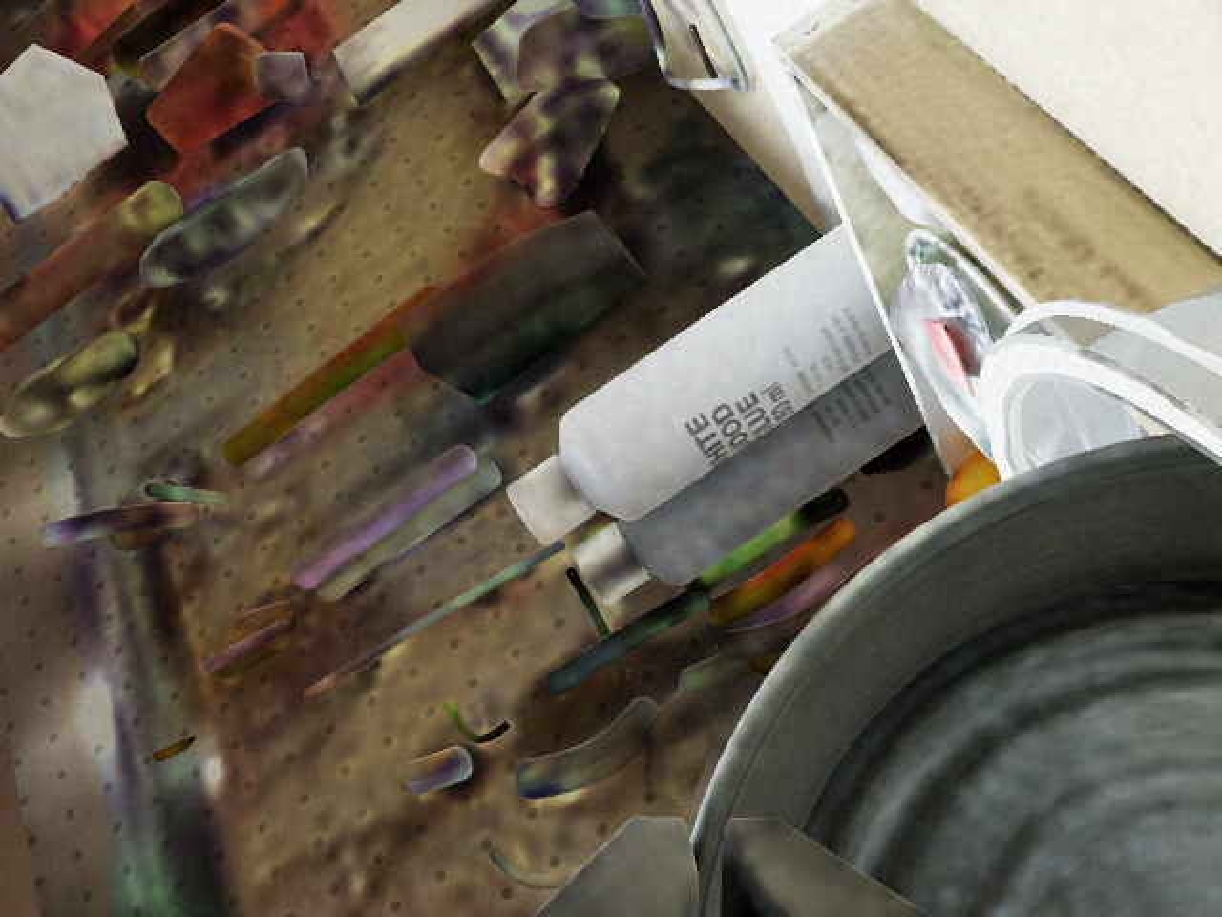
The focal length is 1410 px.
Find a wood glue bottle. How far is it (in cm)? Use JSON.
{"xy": [764, 341], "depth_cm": 52.5}
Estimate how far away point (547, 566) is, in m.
0.694
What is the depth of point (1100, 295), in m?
0.304
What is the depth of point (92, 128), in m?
0.920
